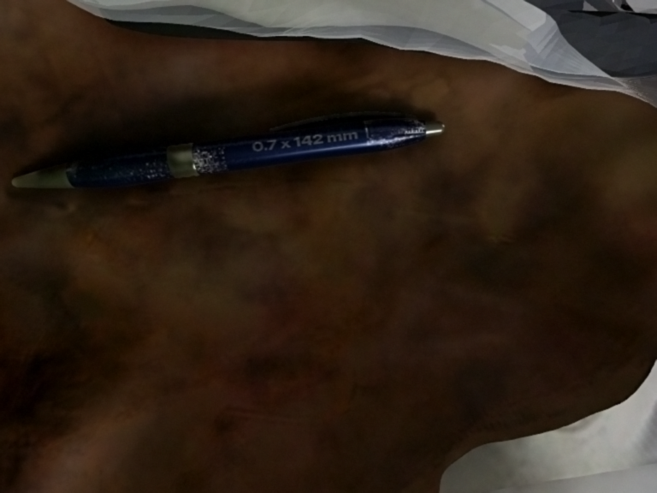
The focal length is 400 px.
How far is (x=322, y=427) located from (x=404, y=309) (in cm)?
4.4

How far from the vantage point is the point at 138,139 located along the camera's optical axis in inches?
5.37

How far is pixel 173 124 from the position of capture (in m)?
0.14

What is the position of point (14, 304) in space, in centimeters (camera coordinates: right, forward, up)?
(-10.1, 12.8, -1.9)

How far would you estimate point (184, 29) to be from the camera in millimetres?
114

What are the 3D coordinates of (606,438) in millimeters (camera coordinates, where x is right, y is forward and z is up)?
(107, 152, -74)

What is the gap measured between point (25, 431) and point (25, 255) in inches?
2.27

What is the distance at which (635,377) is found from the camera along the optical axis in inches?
4.19

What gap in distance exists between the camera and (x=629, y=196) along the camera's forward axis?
4.58 inches

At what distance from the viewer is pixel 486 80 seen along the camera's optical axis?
130 mm

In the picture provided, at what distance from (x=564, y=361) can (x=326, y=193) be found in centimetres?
8.9

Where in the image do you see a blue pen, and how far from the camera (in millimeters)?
(254, 151), 126 millimeters

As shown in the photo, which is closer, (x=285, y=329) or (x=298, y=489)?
(x=298, y=489)

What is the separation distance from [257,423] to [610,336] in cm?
10.6

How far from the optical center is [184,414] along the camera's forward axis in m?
0.12

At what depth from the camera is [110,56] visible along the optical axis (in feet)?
0.42

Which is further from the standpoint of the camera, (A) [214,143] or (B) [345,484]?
(A) [214,143]

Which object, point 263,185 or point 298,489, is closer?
point 298,489
